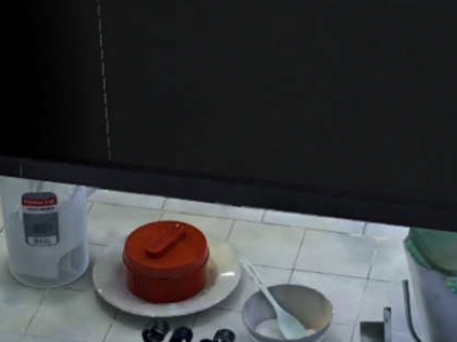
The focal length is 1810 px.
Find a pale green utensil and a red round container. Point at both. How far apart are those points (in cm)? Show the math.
Pale green utensil: pixel (286, 324), depth ≈ 250.7 cm
Red round container: pixel (155, 247), depth ≈ 256.6 cm
Offset across the image ≈ 21.5 cm
Depth offset = 256.6 - 250.7 = 5.9 cm
Straight-line distance = sqrt(offset across the image^2 + depth offset^2) = sqrt(21.5^2 + 5.9^2) = 22.3 cm
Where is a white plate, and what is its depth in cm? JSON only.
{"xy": [214, 293], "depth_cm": 257.2}
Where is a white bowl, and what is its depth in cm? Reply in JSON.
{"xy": [314, 308], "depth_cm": 252.9}
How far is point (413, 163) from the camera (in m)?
1.947
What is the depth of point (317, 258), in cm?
269.0
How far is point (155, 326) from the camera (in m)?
2.160
